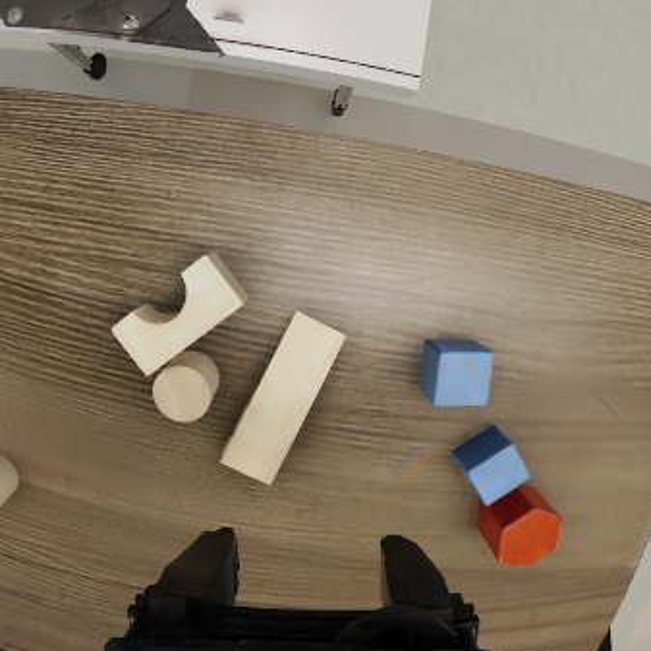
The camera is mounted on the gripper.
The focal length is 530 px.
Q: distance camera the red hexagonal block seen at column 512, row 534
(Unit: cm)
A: Around 26.4 cm
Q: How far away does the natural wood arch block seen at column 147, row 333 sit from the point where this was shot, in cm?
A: Around 24.3 cm
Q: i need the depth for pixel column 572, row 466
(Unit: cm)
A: Around 30.5 cm
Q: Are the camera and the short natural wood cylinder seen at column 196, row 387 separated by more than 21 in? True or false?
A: False
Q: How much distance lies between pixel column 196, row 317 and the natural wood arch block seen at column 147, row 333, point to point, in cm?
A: Around 2.5 cm
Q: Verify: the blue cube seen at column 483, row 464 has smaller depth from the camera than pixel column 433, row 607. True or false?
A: False
